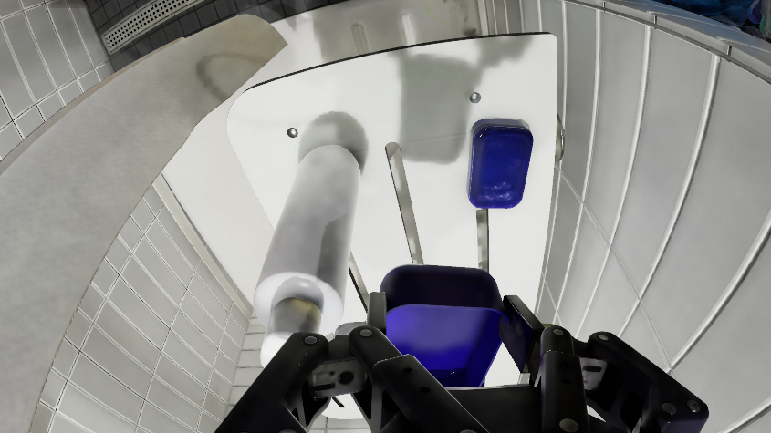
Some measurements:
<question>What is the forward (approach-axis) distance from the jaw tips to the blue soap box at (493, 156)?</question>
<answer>0.192 m along the approach axis.</answer>
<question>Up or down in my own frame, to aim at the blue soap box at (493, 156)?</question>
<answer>It's up.</answer>
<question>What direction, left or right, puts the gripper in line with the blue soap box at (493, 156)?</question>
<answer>The blue soap box at (493, 156)? right.</answer>
